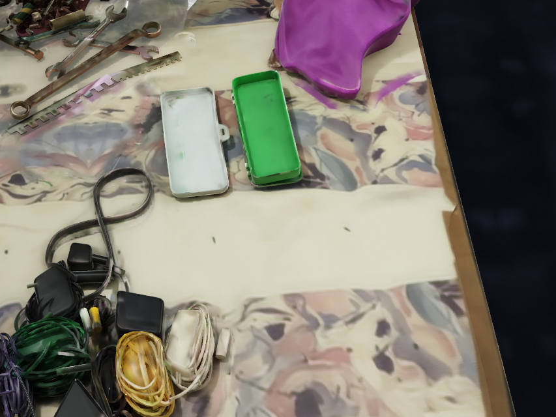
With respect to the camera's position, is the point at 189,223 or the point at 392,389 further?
the point at 189,223

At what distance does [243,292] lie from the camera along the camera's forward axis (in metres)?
1.547

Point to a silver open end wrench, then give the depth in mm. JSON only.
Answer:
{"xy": [59, 68], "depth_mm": 1823}

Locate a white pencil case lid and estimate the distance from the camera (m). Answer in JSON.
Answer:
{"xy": [188, 149], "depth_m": 1.711}

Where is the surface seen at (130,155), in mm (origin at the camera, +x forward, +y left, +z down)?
(1714, 207, -74)

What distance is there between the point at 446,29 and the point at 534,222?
1.859 ft

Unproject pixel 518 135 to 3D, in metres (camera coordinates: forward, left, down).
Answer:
(2.424, -0.476, -0.145)

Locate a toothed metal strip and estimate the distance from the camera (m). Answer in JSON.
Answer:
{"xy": [165, 61], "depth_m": 1.840}

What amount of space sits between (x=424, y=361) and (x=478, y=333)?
8.1 centimetres

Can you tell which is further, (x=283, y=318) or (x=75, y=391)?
(x=283, y=318)

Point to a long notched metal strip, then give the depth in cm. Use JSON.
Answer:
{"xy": [75, 98], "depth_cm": 179.2}

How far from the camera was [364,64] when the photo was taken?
1.828 metres

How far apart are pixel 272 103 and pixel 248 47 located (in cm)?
14.6

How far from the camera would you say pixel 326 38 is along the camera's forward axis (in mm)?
1790

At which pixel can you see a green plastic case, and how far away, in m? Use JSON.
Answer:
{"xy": [271, 119], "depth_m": 1.735}

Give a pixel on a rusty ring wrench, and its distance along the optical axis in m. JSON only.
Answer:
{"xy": [96, 58], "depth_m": 1.826}

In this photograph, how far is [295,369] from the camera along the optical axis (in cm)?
146.7

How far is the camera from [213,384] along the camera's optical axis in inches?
57.30

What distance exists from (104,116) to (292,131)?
27.5cm

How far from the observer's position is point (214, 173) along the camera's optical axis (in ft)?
5.516

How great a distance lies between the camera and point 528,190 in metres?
2.325

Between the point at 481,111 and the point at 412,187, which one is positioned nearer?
the point at 412,187

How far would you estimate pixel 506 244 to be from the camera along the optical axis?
2.239 m
